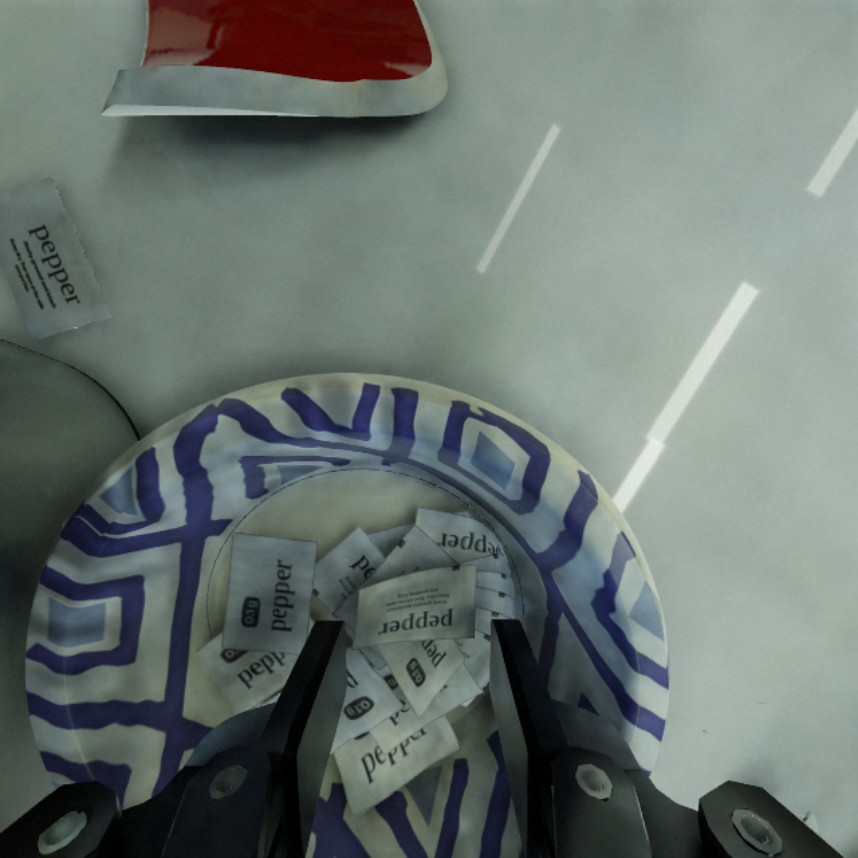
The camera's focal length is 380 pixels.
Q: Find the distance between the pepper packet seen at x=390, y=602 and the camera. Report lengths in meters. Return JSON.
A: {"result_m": 0.11}
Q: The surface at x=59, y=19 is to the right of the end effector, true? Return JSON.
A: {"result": false}
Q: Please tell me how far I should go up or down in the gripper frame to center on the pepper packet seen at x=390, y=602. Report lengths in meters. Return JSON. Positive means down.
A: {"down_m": -0.01}
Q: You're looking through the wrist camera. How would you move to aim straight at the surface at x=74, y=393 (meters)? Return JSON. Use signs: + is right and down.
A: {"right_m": -0.09, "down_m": -0.07}
